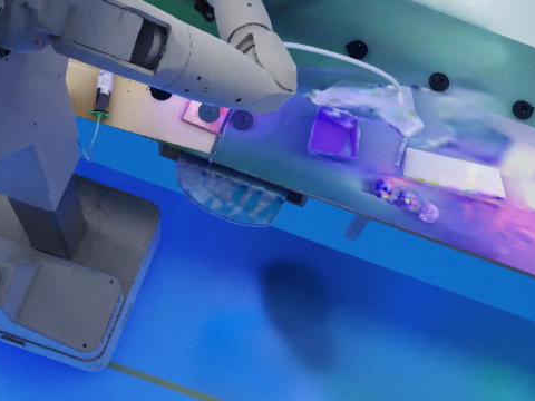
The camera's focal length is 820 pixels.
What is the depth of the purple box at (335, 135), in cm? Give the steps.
True size ≈ 11.3 cm
Opposite edges: (332, 155), (341, 110)
Size in pixels = √((341 − 332)² + (155 − 110)²) = 46 px
Depth = focal length × true size / size in pixels = 820 × 11.3 / 46 = 201.4 cm
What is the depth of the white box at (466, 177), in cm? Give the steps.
True size ≈ 25.8 cm
Opposite edges: (402, 162), (502, 186)
Size in pixels = √((502 − 402)² + (186 − 162)²) = 103 px
Depth = focal length × true size / size in pixels = 820 × 25.8 / 103 = 205.4 cm
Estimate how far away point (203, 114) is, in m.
1.968
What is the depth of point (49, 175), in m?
1.685
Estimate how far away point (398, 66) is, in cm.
212.7
